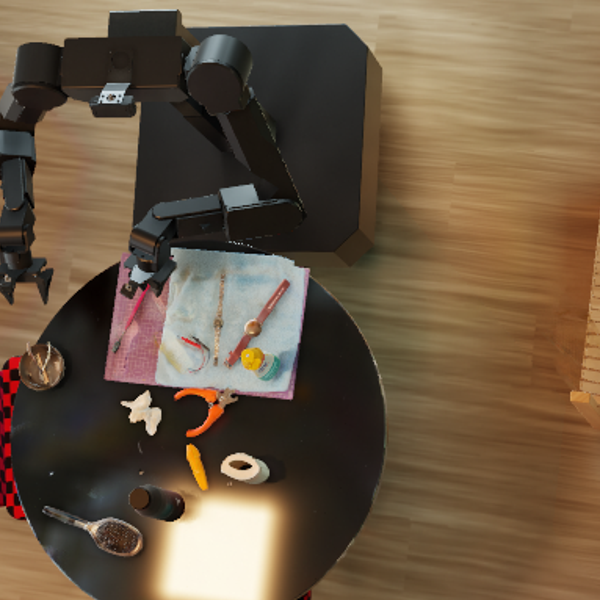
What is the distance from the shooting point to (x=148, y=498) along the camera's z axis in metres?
4.157

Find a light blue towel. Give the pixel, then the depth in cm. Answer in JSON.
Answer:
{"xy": [259, 276], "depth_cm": 442.5}

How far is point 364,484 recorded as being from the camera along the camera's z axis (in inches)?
168.93

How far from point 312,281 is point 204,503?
557mm

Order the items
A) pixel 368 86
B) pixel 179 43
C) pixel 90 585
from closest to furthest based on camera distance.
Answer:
pixel 179 43 → pixel 90 585 → pixel 368 86

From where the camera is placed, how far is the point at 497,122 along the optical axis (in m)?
5.151

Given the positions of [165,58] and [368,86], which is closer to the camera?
[165,58]

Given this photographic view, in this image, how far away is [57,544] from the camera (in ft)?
14.526

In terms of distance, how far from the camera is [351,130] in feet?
16.340

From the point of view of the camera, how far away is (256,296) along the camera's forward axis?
4418 mm

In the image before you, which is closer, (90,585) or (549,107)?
(90,585)

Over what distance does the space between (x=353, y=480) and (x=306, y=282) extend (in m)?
0.459

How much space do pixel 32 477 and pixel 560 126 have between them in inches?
66.43

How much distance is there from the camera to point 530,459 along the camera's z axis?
16.326 feet

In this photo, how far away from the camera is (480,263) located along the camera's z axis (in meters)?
5.095

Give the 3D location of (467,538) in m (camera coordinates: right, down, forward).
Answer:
(0.426, 0.605, 4.977)

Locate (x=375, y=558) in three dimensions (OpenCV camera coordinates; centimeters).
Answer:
(19.3, 66.4, 502.2)

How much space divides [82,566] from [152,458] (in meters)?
0.292
